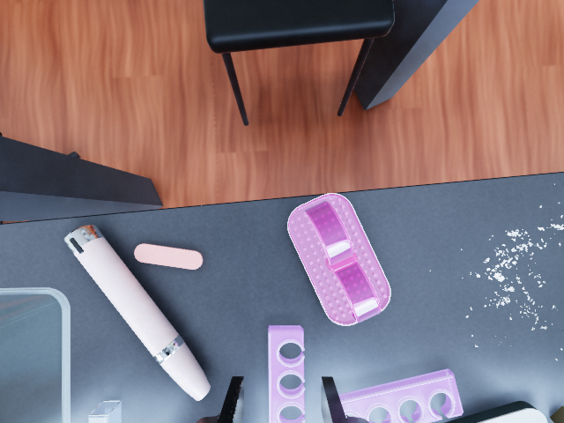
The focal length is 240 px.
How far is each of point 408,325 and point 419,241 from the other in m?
0.060

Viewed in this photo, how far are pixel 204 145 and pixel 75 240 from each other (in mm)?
829

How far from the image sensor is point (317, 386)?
173 millimetres

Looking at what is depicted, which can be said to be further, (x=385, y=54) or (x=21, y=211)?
(x=385, y=54)

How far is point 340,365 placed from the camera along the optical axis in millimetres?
173

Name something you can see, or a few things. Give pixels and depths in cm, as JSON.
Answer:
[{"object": "purple toe separator", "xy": [295, 336], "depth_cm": 16.6}, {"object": "small pink buffer file", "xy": [168, 260], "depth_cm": 17.4}, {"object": "pink nail brush", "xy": [346, 248], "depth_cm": 13.5}]

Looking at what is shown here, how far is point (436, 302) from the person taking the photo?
0.570 feet

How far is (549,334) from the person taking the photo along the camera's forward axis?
17.2 centimetres

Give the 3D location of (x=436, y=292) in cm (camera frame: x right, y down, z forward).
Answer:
(11.0, 5.7, 17.4)

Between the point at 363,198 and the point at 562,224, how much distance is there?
142 mm

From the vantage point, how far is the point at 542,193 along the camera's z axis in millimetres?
175

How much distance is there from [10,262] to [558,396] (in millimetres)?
402

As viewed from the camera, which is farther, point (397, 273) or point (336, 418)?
point (397, 273)

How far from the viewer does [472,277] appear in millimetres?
174

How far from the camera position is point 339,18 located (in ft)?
1.558

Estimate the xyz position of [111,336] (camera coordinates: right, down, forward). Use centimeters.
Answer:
(-12.2, 9.0, 17.6)

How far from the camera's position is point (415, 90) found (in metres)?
0.923

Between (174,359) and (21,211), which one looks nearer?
(174,359)
